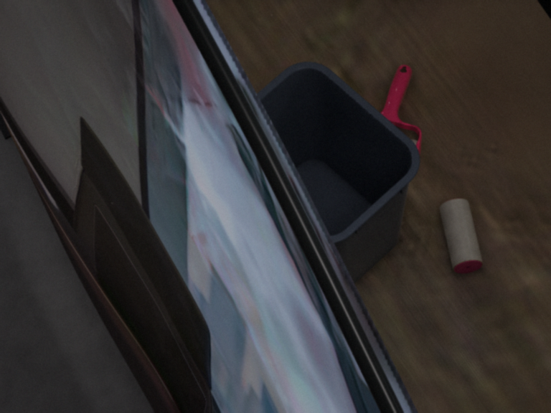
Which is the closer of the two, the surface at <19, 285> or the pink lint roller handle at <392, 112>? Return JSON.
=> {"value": "pink lint roller handle at <392, 112>"}
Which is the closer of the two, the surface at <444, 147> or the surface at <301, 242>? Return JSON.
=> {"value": "surface at <301, 242>"}
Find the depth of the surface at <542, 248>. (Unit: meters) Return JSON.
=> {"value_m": 2.77}
